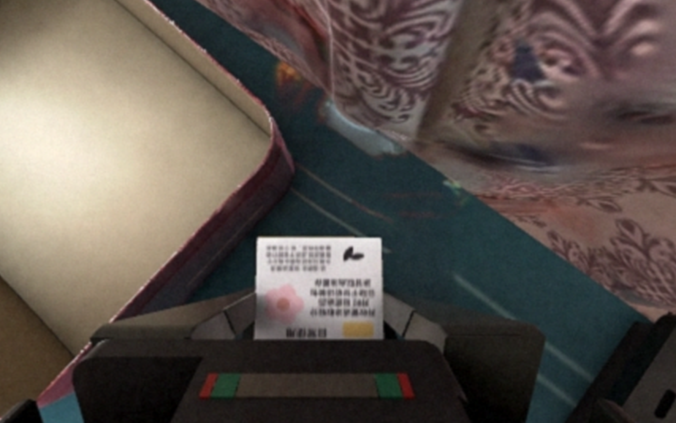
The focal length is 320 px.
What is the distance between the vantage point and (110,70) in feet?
0.707

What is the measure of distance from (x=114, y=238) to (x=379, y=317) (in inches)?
7.00

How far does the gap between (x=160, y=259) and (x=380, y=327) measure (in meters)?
0.150

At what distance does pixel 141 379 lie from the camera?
0.187ft

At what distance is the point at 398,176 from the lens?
20.3cm

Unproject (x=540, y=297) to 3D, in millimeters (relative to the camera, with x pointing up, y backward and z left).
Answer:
(-50, -190, -116)

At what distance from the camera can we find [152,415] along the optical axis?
59 millimetres

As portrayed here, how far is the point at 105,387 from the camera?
0.187ft

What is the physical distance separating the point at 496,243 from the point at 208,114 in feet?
0.648

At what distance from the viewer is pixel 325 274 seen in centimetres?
11.5

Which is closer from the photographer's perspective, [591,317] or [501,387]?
[501,387]

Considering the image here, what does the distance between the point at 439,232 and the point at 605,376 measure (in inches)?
4.53

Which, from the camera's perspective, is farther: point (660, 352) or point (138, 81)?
point (138, 81)

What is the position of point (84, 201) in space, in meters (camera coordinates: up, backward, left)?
(0.006, -0.200, 0.164)

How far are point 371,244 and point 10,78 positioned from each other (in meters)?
0.276

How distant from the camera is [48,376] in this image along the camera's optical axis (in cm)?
16.2

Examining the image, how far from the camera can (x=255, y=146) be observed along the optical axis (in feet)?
0.678

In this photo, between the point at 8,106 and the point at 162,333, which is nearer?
the point at 162,333

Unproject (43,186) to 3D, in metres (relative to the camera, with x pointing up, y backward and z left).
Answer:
(0.016, -0.202, 0.193)

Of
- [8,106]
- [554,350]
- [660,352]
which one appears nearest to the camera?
[660,352]

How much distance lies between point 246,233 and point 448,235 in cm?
12.3

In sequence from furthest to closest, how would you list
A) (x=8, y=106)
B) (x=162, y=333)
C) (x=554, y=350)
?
(x=8, y=106)
(x=554, y=350)
(x=162, y=333)

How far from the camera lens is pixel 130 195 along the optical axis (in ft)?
0.659
